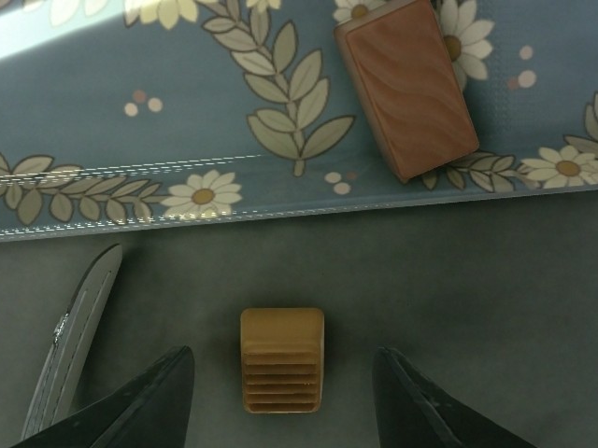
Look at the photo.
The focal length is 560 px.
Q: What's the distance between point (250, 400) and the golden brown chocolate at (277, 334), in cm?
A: 1.9 centimeters.
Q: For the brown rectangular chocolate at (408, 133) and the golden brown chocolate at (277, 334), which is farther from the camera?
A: The golden brown chocolate.
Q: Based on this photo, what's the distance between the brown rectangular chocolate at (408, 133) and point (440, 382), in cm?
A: 8.3 centimeters.
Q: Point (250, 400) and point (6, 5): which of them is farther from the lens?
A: Point (250, 400).
